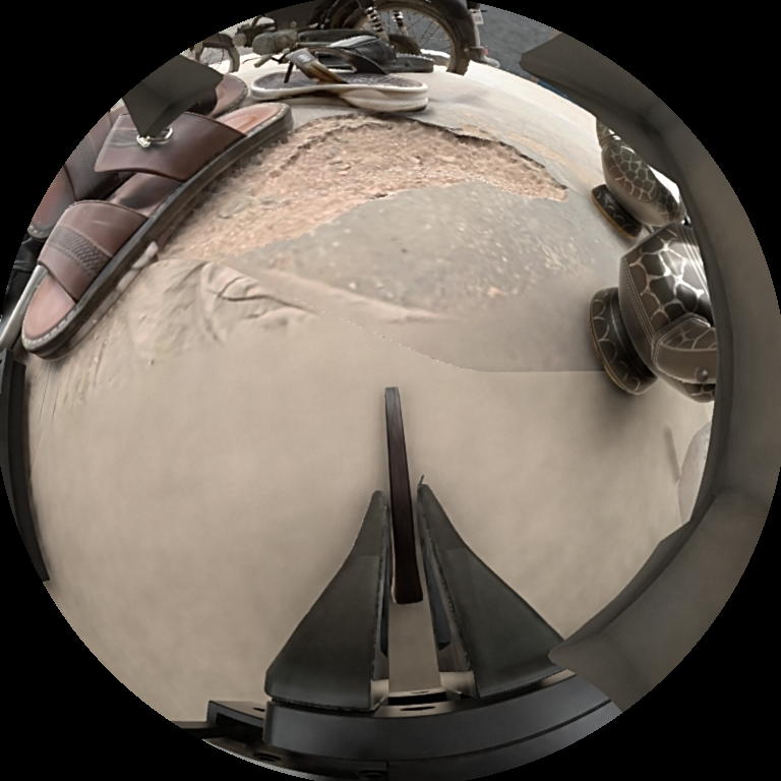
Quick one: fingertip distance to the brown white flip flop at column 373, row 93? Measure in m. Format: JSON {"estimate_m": 0.34}
